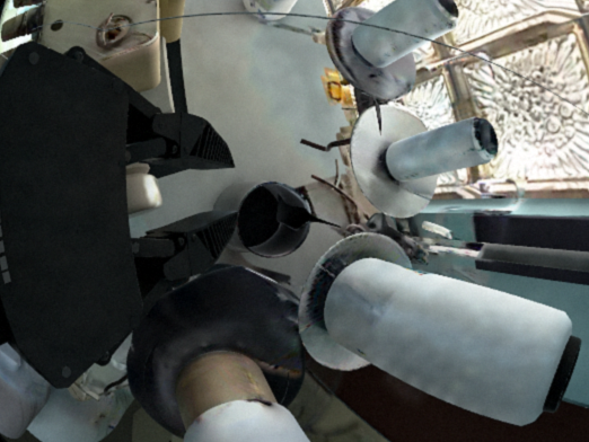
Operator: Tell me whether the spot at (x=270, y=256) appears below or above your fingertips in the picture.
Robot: The spot at (x=270, y=256) appears below the fingertips in the picture.
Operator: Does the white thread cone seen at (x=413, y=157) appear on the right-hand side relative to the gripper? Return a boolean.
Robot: true
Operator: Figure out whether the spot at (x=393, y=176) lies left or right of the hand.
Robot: My answer: right.
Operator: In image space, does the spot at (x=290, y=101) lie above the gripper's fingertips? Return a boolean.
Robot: True.
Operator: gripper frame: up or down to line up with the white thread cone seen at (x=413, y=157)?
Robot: Move the gripper up.
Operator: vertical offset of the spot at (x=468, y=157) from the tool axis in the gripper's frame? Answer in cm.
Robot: It's 2.4 centimetres up in the gripper's frame.
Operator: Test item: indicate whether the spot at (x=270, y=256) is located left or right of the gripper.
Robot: I'm going with right.
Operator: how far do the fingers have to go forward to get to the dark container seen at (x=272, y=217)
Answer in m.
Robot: Around 0.155 metres to go.
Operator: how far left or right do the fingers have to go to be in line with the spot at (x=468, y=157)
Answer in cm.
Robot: It comes to 17.5 centimetres to the right.
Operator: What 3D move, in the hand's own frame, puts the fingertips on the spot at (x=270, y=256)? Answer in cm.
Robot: It's 1.7 centimetres to the right, 6.0 centimetres down and 5.3 centimetres forward.
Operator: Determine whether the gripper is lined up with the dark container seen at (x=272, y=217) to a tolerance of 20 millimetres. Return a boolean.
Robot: false
